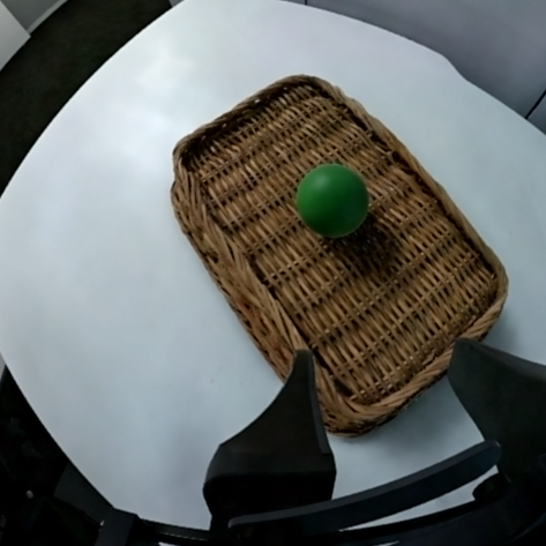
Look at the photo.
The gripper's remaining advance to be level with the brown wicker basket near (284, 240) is 98 millimetres.
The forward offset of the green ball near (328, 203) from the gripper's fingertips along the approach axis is 56 millimetres.
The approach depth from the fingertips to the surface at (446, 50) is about 274 millimetres.
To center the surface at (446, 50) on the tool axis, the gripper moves 191 millimetres right and 288 millimetres up.
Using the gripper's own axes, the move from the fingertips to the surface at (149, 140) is 202 millimetres left, 135 millimetres up and 242 millimetres forward.
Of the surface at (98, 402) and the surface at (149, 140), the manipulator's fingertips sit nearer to the surface at (98, 402).
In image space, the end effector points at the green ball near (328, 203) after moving up.
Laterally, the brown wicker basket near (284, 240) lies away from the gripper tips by 42 millimetres left.
